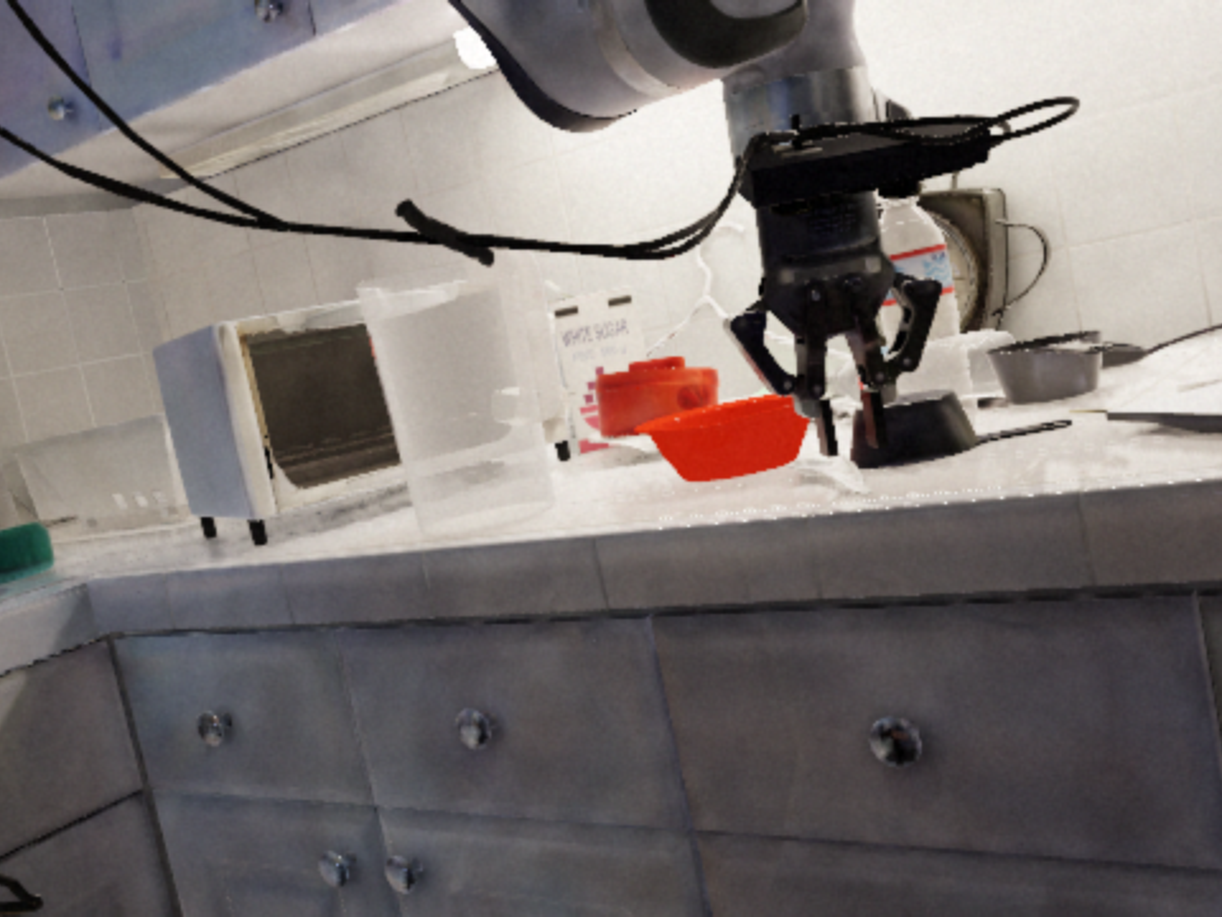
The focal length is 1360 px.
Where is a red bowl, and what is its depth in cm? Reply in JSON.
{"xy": [698, 431], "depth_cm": 102.1}
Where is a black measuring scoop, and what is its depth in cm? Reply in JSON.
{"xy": [933, 431], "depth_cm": 92.3}
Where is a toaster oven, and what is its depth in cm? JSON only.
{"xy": [268, 426], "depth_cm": 124.8}
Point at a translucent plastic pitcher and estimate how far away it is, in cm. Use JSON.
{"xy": [469, 362], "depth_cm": 103.0}
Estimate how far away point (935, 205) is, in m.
1.311
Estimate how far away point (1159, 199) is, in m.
1.233
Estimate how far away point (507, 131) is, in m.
1.651
